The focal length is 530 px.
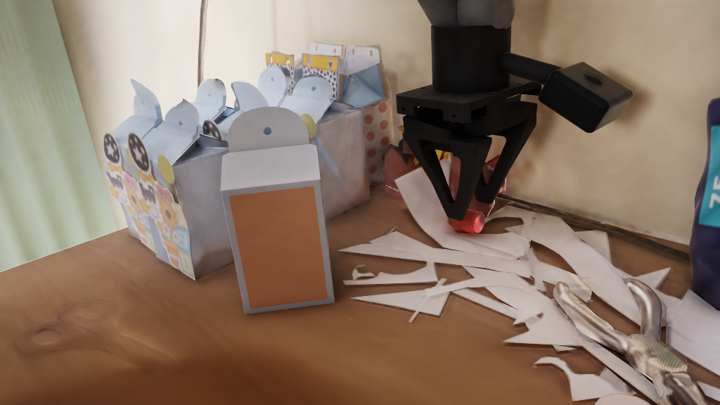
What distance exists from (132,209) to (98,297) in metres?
0.09

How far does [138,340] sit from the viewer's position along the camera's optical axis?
13.56 inches

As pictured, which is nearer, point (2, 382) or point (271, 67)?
point (2, 382)

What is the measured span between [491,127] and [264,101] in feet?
0.61

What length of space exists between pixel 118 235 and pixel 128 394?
242 millimetres

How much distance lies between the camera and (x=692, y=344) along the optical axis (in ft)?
0.97

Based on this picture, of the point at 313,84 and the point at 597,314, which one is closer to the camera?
the point at 597,314

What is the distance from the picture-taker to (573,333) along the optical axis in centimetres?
31.0

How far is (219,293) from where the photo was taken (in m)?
0.39

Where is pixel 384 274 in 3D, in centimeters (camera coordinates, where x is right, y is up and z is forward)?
(1.8, -5.3, 39.1)

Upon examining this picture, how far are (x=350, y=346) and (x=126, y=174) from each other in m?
0.26

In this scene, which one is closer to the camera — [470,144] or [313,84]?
[470,144]

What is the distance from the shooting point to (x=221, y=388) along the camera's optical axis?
0.30 meters

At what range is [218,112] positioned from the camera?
1.589ft

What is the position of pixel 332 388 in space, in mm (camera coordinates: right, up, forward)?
(-15, -102, 289)

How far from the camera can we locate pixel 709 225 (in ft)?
1.06

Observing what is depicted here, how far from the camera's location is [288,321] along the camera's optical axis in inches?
13.79
